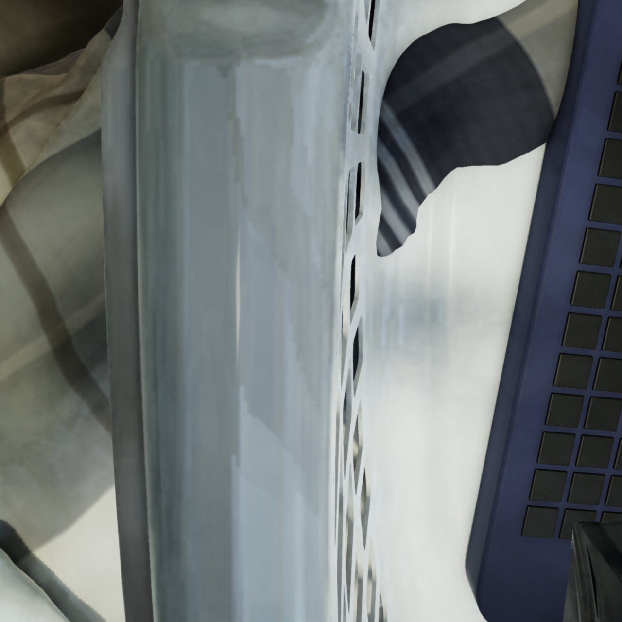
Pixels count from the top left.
Q1. teleop check: sideways distance from claw to the spot at pixel (561, 124) in millimetres? Digits only. Use signs: + is right.
A1. 118

Q2. How much do I need to move up or down, in my own frame, to center the gripper on the spot at pixel (561, 124) in millimetres? Digits only. Count down as positive.
A2. -62

Q3. Before grasping the spot at pixel (581, 262), what lateral and vertical alignment move is needed in millimetres? Digits only. Use signs: + is right and down.
A3. 128, -4

Q4. Along the tool's pointing axis, how far past the tip is the spot at pixel (561, 124) in millimetres? Digits only.
A4. 224

